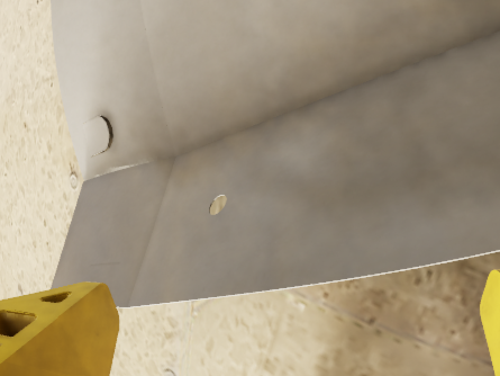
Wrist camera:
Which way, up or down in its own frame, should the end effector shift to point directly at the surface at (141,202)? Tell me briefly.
It's down in the gripper's frame.
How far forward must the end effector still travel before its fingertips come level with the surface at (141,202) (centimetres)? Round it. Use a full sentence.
The gripper's remaining advance to be level with the surface at (141,202) is 10 centimetres.
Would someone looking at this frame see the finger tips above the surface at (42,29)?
No.
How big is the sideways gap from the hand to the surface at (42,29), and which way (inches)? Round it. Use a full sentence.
The arm's lateral step to align the jaws with the surface at (42,29) is 7 inches to the left.
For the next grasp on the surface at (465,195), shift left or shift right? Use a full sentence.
Relative to the gripper, the surface at (465,195) is on the right.
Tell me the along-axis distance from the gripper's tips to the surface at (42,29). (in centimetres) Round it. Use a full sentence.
To be level with the surface at (42,29), the gripper must still advance 23 centimetres.
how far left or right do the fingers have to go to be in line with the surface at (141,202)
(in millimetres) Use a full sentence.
The TCP must translate sideways to align with the surface at (141,202), by 72 millimetres to the left.
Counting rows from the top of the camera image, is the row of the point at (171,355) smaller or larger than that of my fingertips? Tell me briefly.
The row number is larger for the point at (171,355).
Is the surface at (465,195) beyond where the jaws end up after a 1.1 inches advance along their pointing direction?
No
